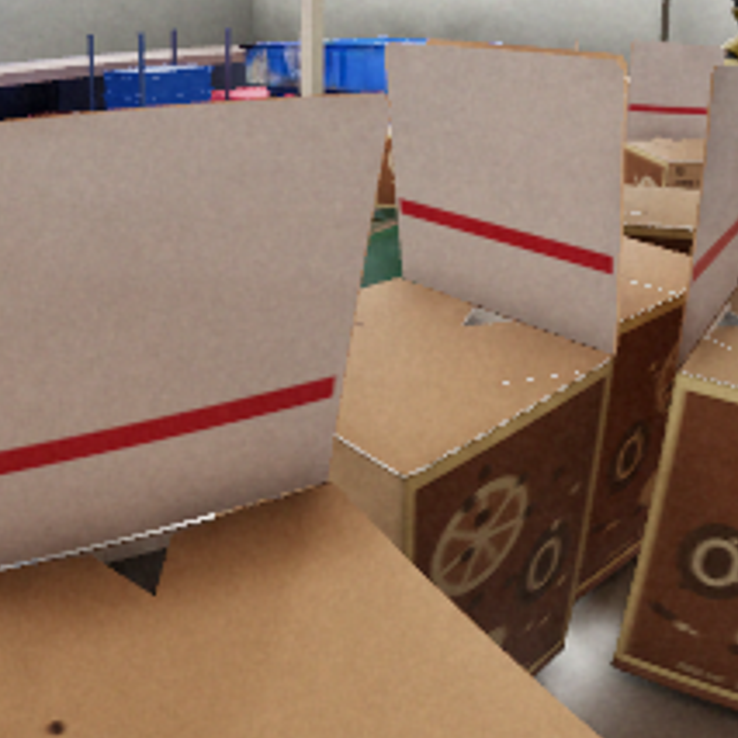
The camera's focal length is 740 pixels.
(1) Need the farther of the spot at pixel (341, 261) and the spot at pixel (362, 438) from the camera.
Solution: The spot at pixel (362, 438)
(2) how far past the spot at pixel (427, 587) is the spot at pixel (673, 466), depth-wise
(in cm)
Solution: 6.7 cm
(3) How far from the camera would you say the spot at pixel (29, 213) is? (in cm)
Solution: 6.9 cm
(4) For this image, determine the depth of the spot at pixel (445, 712). (in cm)
Solution: 8.2 cm
